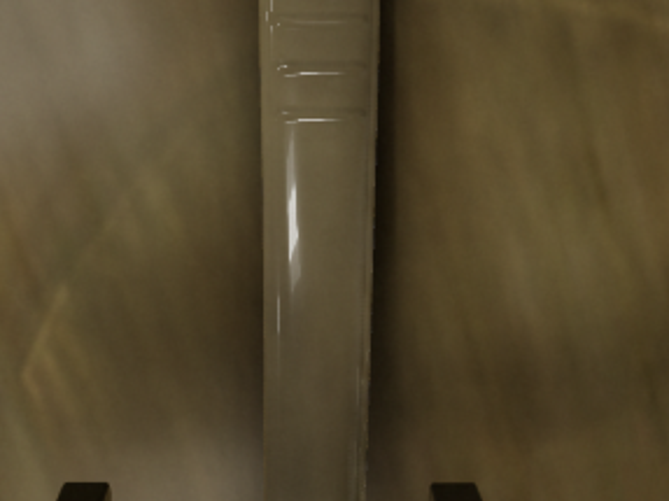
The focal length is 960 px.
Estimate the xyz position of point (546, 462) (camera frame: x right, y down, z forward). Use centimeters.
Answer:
(4.3, 4.3, 19.6)

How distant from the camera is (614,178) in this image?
0.613 ft

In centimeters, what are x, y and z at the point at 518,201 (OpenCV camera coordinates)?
(3.5, -0.9, 18.7)

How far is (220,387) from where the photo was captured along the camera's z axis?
0.19 m

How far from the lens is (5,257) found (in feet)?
0.60

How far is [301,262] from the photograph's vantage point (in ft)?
0.55

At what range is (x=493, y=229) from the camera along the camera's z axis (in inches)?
7.37

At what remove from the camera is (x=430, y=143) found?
0.18 metres

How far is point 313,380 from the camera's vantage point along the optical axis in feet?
0.56

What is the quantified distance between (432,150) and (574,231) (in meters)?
0.03

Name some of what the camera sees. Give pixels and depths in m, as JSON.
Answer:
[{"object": "spoon", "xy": [315, 453], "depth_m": 0.171}]

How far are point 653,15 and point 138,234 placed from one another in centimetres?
10.4

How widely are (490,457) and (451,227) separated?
0.05 meters

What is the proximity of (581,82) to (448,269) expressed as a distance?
1.66 inches

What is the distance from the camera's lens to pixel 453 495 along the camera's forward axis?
143mm
